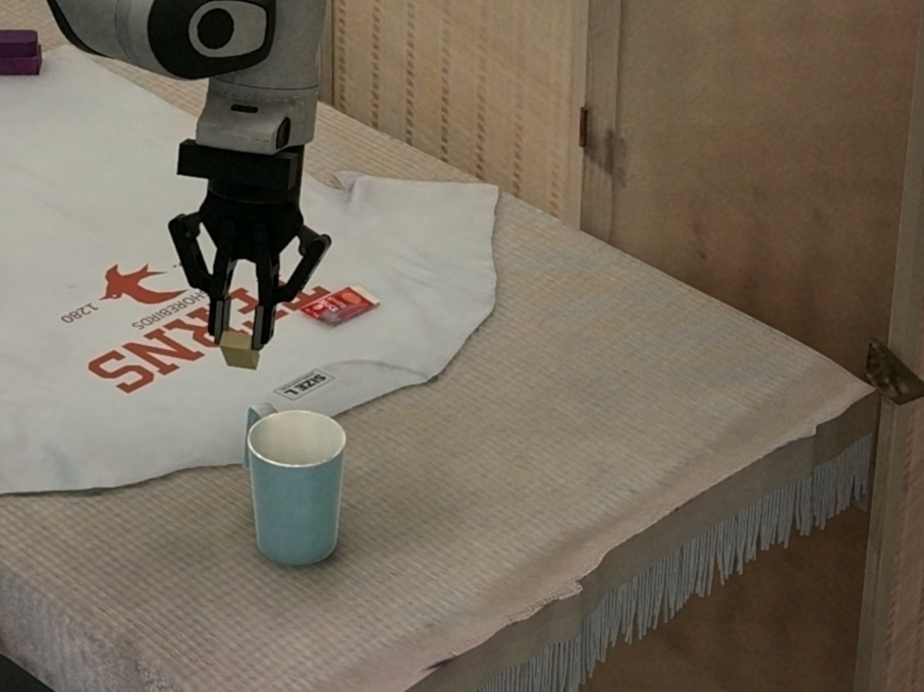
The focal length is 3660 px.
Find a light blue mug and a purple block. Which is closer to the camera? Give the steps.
Light blue mug: pixel (316, 443), depth ≈ 296.5 cm
Purple block: pixel (28, 59), depth ≈ 362.0 cm
Depths: 296.5 < 362.0
Answer: light blue mug
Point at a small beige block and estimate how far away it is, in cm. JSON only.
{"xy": [247, 357], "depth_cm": 296.2}
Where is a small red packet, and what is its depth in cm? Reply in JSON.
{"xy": [357, 299], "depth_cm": 327.8}
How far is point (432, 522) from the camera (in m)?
3.007
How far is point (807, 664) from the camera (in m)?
3.736
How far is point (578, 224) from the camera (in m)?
3.460
